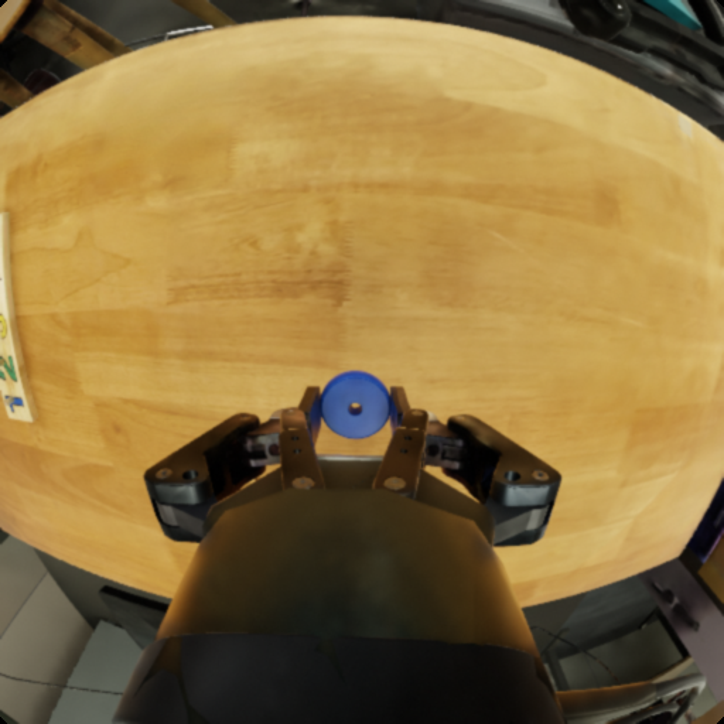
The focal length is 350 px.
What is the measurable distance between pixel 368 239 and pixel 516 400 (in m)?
0.165

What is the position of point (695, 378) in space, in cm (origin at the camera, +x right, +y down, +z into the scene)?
(35.7, 1.7, 25.3)

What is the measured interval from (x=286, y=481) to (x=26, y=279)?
338 millimetres

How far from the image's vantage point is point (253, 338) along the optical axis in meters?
0.237

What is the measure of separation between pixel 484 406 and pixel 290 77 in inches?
11.04

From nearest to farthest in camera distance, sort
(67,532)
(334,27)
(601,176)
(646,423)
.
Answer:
1. (334,27)
2. (601,176)
3. (646,423)
4. (67,532)

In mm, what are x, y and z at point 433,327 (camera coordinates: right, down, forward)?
(49, -24, 236)

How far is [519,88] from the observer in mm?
181

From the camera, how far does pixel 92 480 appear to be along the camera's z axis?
0.914ft

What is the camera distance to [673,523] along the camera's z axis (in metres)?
0.323

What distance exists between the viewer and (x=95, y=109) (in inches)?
6.84

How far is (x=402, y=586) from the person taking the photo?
0.039 m

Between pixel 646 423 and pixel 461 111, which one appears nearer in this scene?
pixel 461 111

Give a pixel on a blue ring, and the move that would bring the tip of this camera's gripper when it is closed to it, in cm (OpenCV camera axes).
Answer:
(371, 395), offset (0.8, -0.5, -1.4)

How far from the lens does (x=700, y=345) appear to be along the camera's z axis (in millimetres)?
242

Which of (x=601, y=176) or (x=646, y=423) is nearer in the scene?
(x=601, y=176)

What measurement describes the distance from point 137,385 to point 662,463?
0.539 m

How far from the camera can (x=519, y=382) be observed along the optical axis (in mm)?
249
